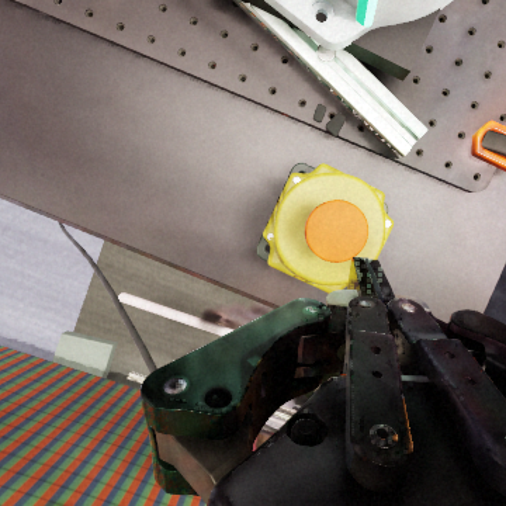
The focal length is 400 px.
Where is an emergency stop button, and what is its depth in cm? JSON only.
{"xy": [328, 229], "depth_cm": 24.1}
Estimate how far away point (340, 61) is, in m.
0.289
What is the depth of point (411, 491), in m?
0.071
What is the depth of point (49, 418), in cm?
83.7
